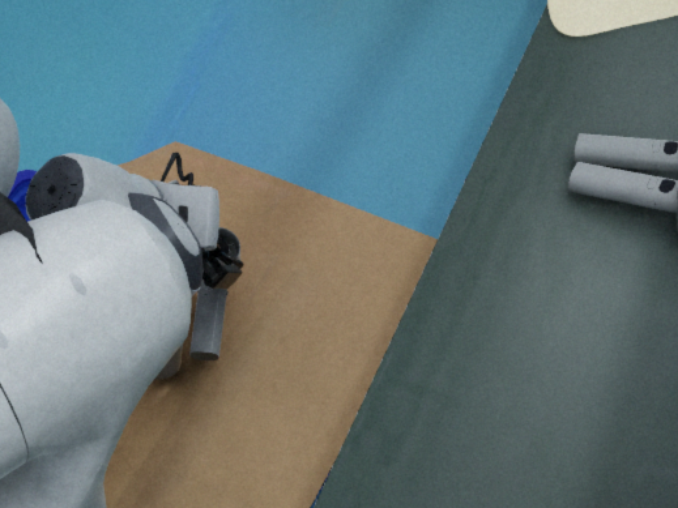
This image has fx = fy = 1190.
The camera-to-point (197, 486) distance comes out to 130 centimeters.
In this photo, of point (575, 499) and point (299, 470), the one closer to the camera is point (575, 499).
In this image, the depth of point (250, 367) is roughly 141 centimeters.
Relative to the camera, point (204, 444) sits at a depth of 134 centimeters.
